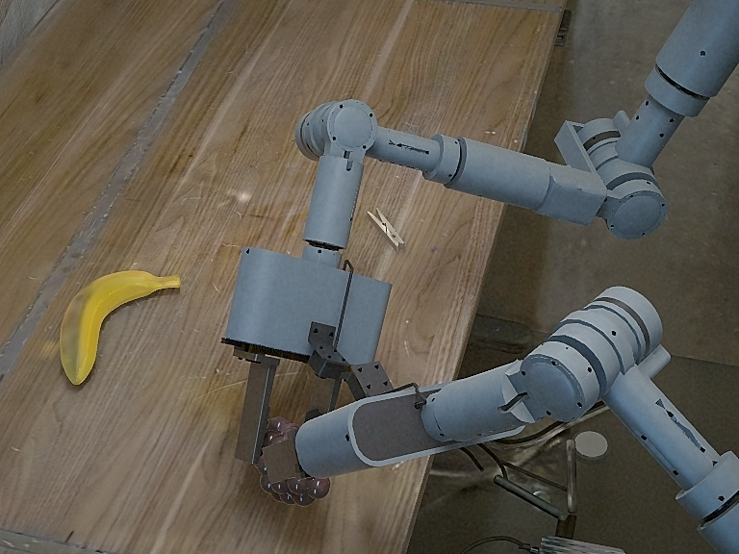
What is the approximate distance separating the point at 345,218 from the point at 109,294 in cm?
34.7

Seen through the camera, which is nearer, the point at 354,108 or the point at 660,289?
the point at 354,108

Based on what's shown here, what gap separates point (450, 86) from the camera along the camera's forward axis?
66.70 inches

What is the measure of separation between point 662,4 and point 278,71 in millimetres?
676

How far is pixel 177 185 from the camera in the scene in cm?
155.5

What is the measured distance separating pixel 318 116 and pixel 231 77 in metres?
0.577

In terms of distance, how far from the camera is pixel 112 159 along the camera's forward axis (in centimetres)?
159.9

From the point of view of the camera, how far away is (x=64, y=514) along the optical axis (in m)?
1.191

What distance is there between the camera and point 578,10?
81.33 inches

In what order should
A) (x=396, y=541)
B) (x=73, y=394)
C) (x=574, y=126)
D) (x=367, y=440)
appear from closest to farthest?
1. (x=367, y=440)
2. (x=396, y=541)
3. (x=73, y=394)
4. (x=574, y=126)

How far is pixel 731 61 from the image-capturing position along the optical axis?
1.259 m

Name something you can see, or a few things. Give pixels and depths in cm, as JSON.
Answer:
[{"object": "wooden clothespin", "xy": [400, 244], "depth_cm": 144.9}, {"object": "yellow toy banana", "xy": [72, 329], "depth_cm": 132.0}]

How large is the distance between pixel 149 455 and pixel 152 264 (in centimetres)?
28.3

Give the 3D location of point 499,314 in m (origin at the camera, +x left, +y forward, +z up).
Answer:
(-0.264, 2.558, -0.075)

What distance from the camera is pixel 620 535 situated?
7.213ft

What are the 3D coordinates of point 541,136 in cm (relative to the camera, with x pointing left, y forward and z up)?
(-30.6, 224.8, 25.1)

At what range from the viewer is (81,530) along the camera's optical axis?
1177 millimetres

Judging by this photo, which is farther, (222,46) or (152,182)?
(222,46)
